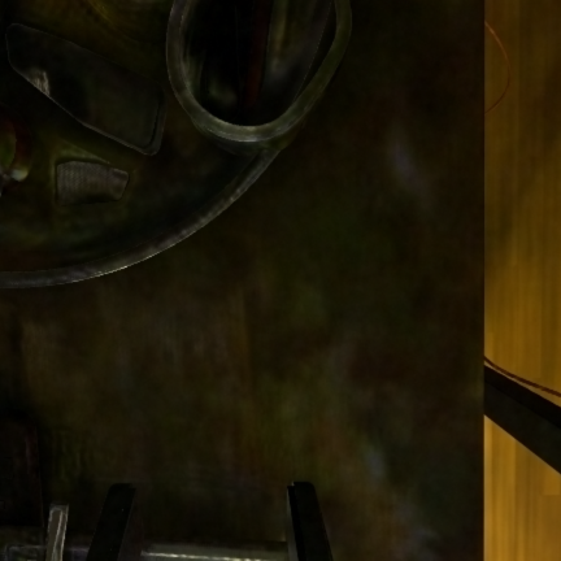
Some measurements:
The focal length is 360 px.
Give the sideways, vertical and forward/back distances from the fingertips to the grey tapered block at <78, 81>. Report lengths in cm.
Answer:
left: 6.4, up: 11.3, forward: 11.9
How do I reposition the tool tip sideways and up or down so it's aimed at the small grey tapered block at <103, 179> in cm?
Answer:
left: 5.7, up: 7.1
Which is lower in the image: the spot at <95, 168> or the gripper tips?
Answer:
the gripper tips
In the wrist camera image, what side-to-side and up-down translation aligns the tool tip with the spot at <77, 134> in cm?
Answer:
left: 7.1, up: 9.1
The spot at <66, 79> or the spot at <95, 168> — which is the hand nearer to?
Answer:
spot at <95, 168>
